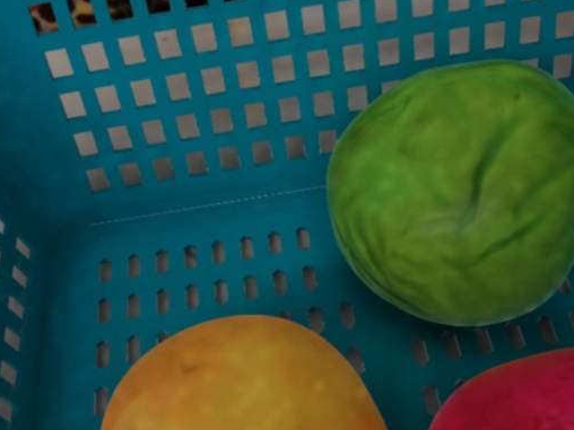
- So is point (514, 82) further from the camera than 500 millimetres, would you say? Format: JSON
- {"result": false}
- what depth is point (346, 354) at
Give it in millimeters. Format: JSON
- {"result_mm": 227}
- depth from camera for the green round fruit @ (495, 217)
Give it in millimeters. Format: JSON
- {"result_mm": 185}
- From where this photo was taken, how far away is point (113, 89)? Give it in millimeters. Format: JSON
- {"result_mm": 314}
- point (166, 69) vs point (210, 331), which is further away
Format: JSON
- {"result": "point (166, 69)"}
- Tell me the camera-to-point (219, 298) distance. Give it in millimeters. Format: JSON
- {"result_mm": 247}
